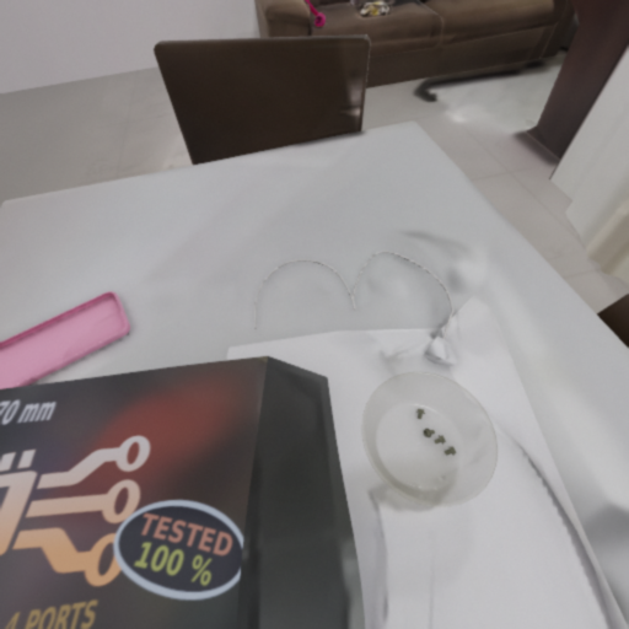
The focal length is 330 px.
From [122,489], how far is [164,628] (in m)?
0.078

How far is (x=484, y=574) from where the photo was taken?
0.224m

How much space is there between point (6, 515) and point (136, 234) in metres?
0.410

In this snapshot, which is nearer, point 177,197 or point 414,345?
point 414,345

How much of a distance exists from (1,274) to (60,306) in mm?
136

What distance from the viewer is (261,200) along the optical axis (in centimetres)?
54.2

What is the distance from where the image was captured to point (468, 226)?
0.474 m

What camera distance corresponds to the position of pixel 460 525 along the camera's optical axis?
0.240 meters

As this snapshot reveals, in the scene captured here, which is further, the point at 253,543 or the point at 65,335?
the point at 65,335

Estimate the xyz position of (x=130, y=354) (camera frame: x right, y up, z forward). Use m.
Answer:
(-0.218, -0.047, 0.392)

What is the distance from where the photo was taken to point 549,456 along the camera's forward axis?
0.794 feet

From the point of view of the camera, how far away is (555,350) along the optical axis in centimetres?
35.7

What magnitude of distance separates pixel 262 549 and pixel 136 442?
11.0 centimetres

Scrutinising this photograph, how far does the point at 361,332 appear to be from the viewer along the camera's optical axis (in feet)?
1.082

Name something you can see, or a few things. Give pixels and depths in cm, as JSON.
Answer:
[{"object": "pink phone case", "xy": [52, 351], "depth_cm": 40.0}, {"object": "translucent plastic tub", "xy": [467, 433], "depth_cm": 26.3}]

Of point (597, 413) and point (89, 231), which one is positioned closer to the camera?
point (597, 413)

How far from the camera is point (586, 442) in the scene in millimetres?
304

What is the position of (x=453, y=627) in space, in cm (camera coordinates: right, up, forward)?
(8.9, -20.0, 21.1)
